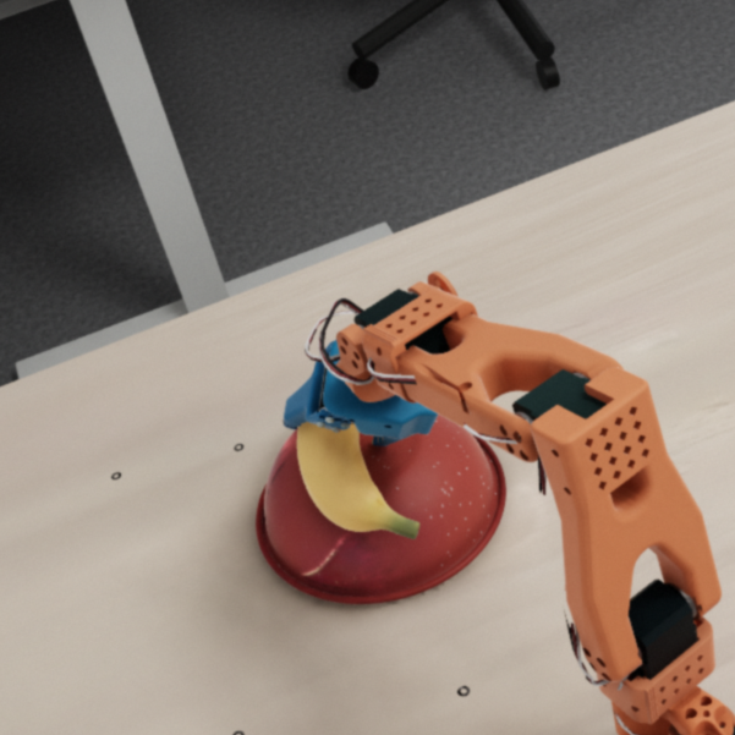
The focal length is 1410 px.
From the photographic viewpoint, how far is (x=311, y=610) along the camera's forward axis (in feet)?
2.821

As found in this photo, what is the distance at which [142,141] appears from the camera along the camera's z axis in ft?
6.687

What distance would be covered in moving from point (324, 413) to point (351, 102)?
6.563ft

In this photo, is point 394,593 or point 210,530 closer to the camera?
point 394,593

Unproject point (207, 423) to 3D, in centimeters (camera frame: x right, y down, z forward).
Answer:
(-11.5, 4.0, 100.5)

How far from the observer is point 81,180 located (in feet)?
8.871

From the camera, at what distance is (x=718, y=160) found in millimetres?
1109

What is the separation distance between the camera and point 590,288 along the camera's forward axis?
40.50 inches

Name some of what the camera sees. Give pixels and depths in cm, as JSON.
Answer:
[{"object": "banana", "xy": [352, 497], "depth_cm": 80.6}]

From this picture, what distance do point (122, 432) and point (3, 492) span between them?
94 mm

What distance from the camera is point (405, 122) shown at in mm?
2618

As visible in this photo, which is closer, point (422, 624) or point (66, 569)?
point (422, 624)

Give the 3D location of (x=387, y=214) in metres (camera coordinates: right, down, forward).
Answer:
(0.033, -0.261, 2.419)

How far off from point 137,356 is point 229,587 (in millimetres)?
257

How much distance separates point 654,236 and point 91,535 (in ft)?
1.530

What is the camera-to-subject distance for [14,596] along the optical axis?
0.919 metres

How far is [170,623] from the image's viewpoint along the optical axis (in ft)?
2.871

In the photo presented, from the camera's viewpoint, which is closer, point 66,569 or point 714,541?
point 714,541
